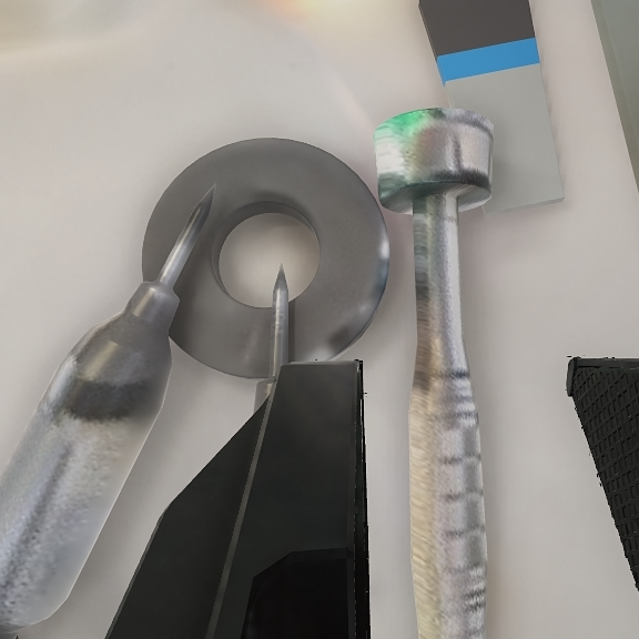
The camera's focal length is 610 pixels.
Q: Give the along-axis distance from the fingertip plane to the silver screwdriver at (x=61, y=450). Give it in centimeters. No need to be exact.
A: About 1 centimeter.
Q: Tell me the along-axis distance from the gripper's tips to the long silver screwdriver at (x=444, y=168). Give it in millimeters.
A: 31 millimeters from the fingertips.
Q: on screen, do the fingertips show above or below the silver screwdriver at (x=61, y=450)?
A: In the image, the fingertips are above the silver screwdriver at (x=61, y=450).
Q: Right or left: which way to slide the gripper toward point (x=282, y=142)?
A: Looks like left.
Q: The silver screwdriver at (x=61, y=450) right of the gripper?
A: No
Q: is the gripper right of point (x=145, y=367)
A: Yes
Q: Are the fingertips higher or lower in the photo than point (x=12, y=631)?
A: In the photo, the fingertips appear higher than point (x=12, y=631).
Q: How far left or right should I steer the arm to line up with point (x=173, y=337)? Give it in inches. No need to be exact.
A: For point (x=173, y=337): 2 inches left.
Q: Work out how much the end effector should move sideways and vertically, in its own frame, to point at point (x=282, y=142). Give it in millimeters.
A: The gripper should go 29 millimeters left and 29 millimeters up.
